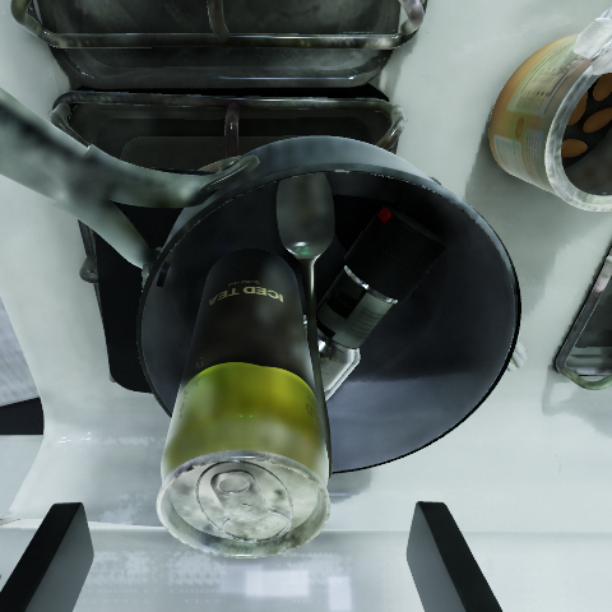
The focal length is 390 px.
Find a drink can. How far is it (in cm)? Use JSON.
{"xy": [258, 399], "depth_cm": 12.3}
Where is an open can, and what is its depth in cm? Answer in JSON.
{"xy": [518, 134], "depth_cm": 21.9}
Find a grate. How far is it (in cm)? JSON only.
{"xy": [28, 22], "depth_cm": 20.3}
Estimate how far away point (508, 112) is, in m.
0.227
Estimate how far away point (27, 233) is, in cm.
28.4
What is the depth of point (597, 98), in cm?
23.6
